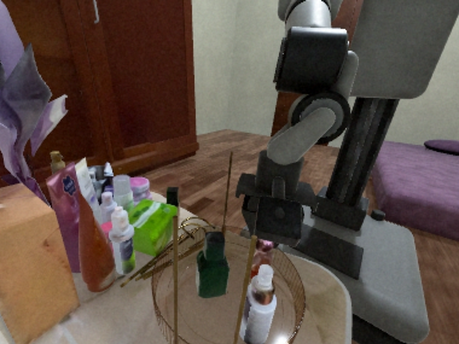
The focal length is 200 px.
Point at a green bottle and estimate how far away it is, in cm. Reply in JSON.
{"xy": [215, 286], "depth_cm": 31.5}
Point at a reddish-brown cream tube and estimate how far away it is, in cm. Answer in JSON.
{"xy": [91, 239], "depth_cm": 29.6}
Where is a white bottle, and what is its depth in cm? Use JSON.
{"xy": [117, 240], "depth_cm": 34.7}
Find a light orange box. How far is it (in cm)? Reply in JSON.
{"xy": [4, 221], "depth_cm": 23.2}
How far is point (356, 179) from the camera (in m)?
0.66
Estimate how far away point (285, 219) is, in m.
0.19
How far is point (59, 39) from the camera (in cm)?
92.9
